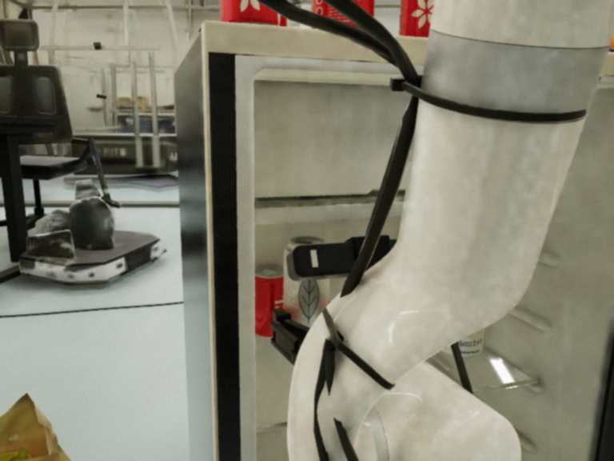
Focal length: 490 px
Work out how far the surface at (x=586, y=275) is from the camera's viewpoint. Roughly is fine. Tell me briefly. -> I'd estimate 57 centimeters.
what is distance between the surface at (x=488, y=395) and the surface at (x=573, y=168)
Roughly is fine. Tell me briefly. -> The distance is about 37 centimeters.
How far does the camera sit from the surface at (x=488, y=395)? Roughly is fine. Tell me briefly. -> The depth is 74 centimeters.
